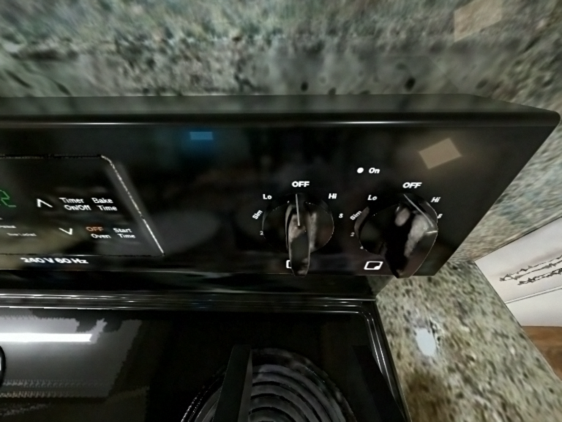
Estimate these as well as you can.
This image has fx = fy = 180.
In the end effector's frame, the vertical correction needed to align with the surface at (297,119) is 108 millimeters up.
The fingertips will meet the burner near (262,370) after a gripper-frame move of 32 millimeters left, 173 millimeters down and 129 millimeters forward.
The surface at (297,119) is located 117 millimeters from the end effector's fingertips.
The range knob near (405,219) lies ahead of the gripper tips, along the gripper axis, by 43 millimeters.
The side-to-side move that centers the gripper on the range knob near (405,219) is 68 millimeters right.
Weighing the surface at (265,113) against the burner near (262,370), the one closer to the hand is the surface at (265,113).
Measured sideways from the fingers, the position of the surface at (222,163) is 45 millimeters left.
